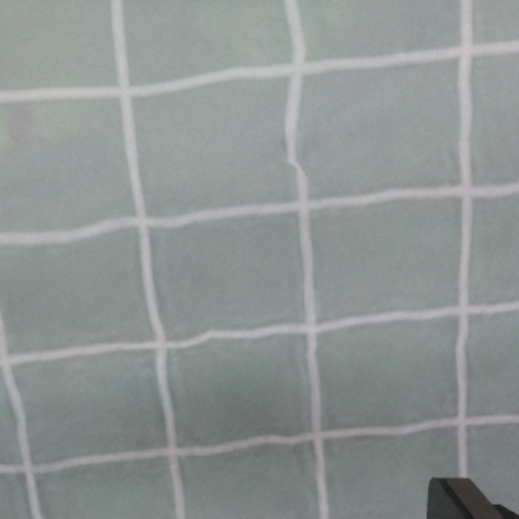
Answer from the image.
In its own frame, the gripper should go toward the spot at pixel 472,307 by 8 cm right and 3 cm up.
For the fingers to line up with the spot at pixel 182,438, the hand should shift 1 cm left.
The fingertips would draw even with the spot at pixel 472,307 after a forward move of 8 cm.
